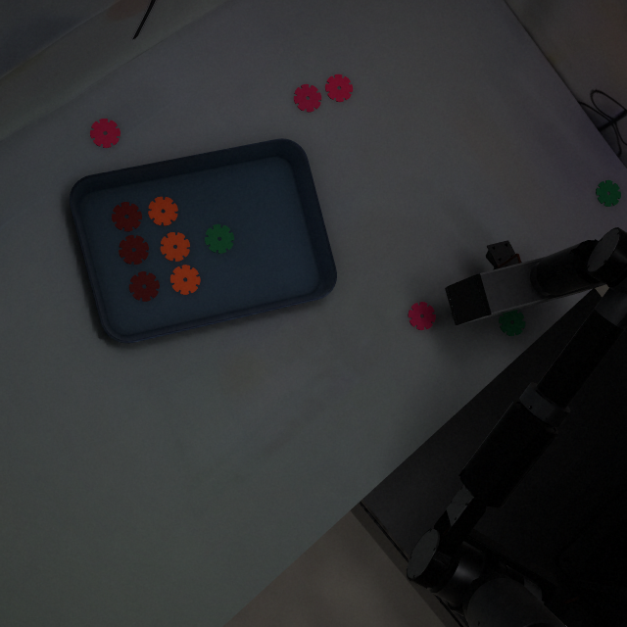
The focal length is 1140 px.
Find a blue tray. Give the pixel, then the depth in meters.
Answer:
(277, 213), 1.312 meters

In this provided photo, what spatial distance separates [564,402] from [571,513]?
704 mm

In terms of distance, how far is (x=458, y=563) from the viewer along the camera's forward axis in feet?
3.733

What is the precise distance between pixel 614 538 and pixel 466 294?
717mm

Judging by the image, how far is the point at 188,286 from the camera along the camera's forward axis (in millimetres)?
1275

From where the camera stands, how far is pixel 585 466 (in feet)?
5.758

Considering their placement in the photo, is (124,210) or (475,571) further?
(124,210)

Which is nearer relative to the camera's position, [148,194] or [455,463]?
[148,194]

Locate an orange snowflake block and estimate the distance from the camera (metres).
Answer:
(169, 248), 1.276 metres

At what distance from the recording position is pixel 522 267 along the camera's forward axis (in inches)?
46.43

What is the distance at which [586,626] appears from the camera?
1722 mm

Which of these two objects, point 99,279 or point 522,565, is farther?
point 99,279

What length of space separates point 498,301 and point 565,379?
125 mm

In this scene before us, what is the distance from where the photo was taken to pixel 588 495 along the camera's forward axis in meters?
1.750

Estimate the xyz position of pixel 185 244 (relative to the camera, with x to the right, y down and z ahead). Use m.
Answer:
(-0.143, -0.077, 1.281)

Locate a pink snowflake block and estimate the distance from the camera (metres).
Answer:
[307, 92], 1.340 metres

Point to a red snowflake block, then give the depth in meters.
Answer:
(120, 220), 1.267 meters

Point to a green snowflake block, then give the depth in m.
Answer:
(506, 321), 1.361 m

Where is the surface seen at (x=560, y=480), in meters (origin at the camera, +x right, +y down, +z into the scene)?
(0.378, 0.255, 1.743)

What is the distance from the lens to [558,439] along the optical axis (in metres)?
1.750

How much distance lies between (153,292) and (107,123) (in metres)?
0.197

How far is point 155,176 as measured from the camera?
1.277 m
